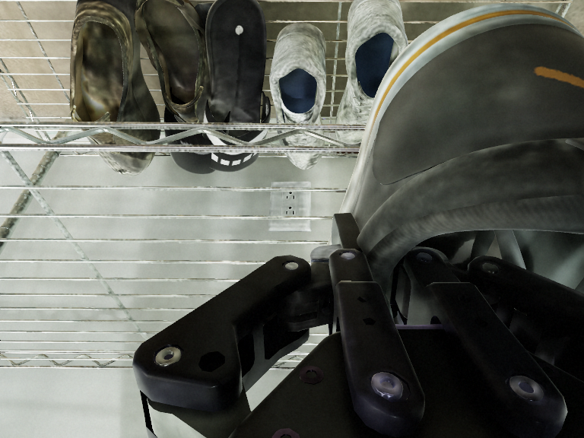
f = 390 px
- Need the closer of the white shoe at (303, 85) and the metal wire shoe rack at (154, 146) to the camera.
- the metal wire shoe rack
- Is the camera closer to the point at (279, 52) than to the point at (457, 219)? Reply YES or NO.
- NO
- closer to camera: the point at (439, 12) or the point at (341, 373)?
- the point at (341, 373)
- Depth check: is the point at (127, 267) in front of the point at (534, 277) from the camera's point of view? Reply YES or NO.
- NO
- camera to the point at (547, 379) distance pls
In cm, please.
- about 7.3 cm
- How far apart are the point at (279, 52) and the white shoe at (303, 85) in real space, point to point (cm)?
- about 10.3 cm
